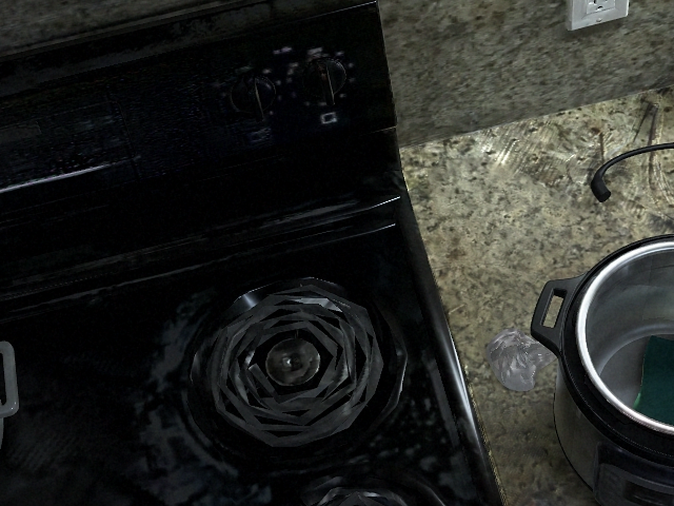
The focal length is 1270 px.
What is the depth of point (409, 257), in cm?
138.2
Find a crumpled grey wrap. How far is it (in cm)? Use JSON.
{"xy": [524, 358], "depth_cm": 134.1}
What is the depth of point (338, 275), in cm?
138.7
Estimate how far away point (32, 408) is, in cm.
133.7
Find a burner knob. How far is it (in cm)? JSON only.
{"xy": [260, 94], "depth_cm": 123.8}
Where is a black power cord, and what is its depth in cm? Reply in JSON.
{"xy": [596, 185], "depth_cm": 143.1}
